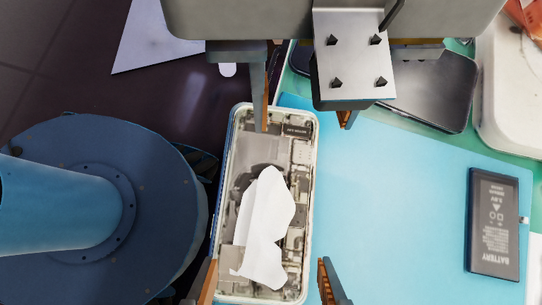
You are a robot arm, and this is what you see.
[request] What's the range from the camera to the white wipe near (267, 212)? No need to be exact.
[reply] 20 centimetres
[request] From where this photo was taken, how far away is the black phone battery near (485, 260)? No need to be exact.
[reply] 22 centimetres
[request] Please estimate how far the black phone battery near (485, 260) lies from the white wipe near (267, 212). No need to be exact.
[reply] 17 centimetres
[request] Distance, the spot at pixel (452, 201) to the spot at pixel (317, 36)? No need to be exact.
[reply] 21 centimetres
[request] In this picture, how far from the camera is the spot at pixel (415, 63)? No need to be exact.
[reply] 26 centimetres
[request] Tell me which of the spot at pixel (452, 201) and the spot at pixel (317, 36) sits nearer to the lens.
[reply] the spot at pixel (317, 36)
